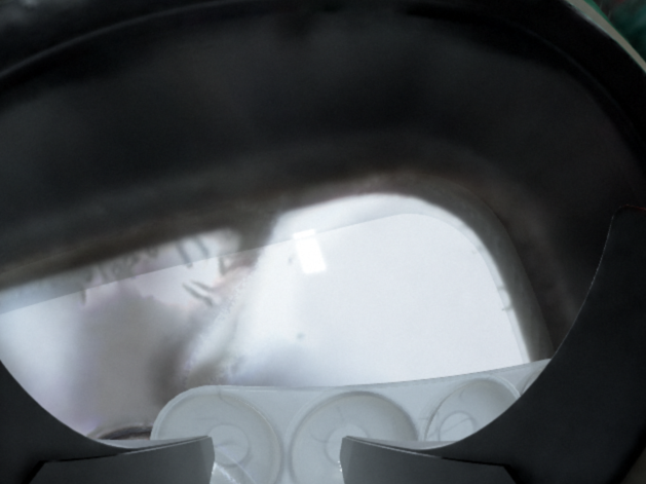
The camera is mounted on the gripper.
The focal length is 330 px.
> Is point (484,22) left or right of the robot hand? Use a full sentence.
In the photo, point (484,22) is found to the right of the gripper.
> Alignment to point (294,1), two components please: lateral and vertical. Report lengths in mm. Use a full sentence.
To center point (294,1) on the tool axis, the gripper moves 5 millimeters right and 146 millimeters up.
> Distance from the jaw tips to point (484,22) along the approach axis (mm)? Use a full sentence.
In the pointing direction, the distance still to close between the jaws and point (484,22) is 24 millimeters.
> What distance separates point (294,1) from the camera (mm)? Use a full sentence.
The distance between the camera and point (294,1) comes out to 77 millimeters.
> In the gripper frame, how far must I translate up or down so I'm aligned with point (484,22) (mm)? Use a full sentence.
Seen from the wrist camera, point (484,22) sits off the gripper axis vertically, at 160 millimeters up.
